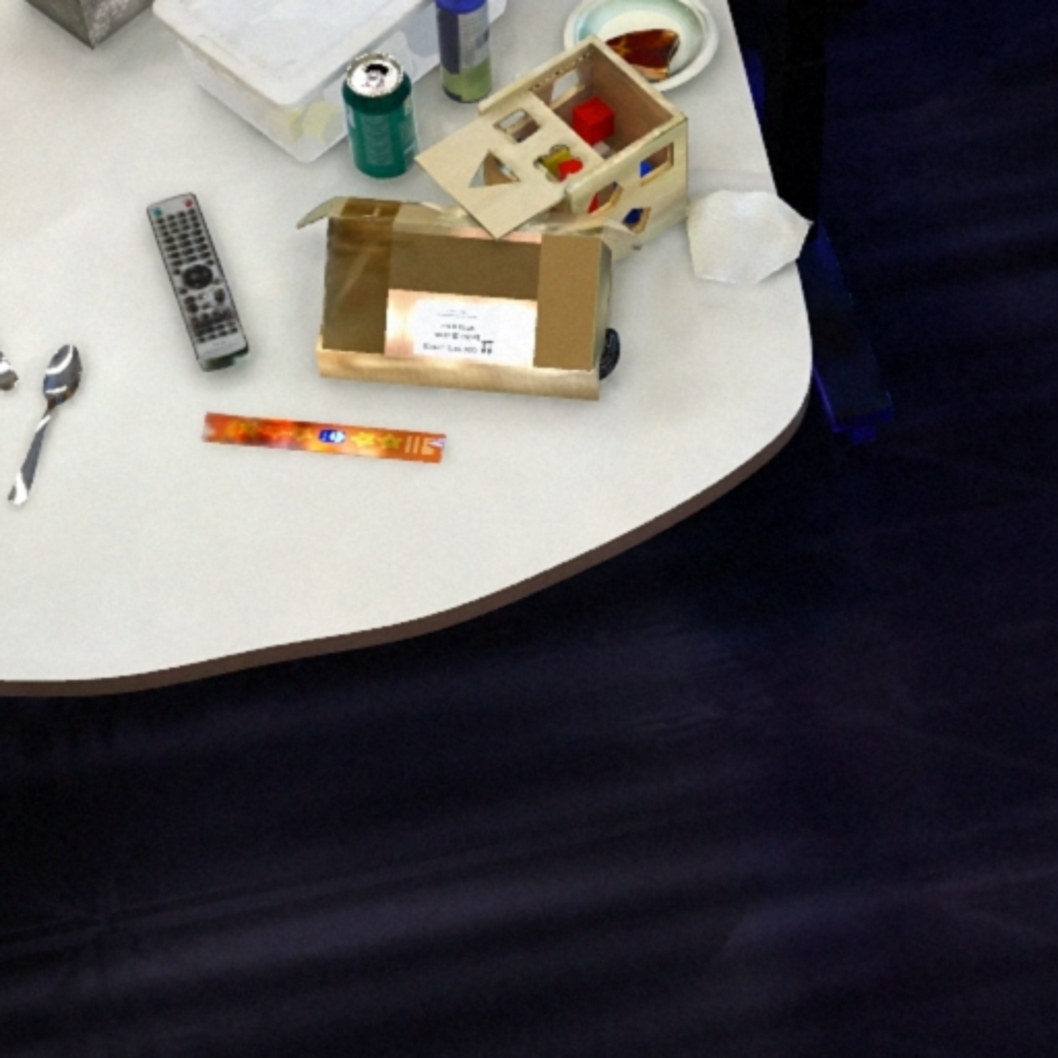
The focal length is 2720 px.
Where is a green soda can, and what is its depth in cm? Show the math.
Location: (372, 122)
Edges: (371, 54), (390, 179)
Size in pixels = sqrt((390 - 371)^2 + (179 - 54)^2) = 126 px
True size ≈ 12.7 cm
Distance from the camera = focal length * true size / size in pixels = 2720 * 12.7 / 126 = 274.2 cm
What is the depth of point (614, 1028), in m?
2.923
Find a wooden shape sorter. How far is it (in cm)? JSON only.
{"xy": [513, 164], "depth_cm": 246.0}
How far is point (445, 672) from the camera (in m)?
3.182
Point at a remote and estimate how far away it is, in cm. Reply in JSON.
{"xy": [218, 331], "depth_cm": 251.0}
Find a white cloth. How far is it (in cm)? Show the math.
Location: (755, 244)
Edges: (688, 232), (803, 243)
Size in pixels = sqrt((803 - 688)^2 + (243 - 232)^2) = 116 px
True size ≈ 10.9 cm
Distance from the camera = focal length * true size / size in pixels = 2720 * 10.9 / 116 = 255.6 cm
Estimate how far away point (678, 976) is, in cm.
295.1
